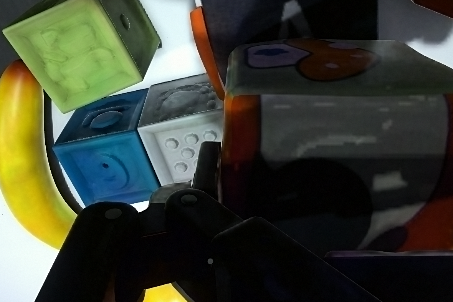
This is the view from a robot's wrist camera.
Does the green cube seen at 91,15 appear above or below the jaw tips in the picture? Above.
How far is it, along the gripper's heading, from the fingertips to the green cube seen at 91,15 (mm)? 71 millimetres.
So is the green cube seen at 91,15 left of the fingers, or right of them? Left.
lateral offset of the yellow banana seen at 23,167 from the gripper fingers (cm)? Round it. 18 centimetres to the left.
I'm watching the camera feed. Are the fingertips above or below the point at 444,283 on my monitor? Above.
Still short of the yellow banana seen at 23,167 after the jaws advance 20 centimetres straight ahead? No.
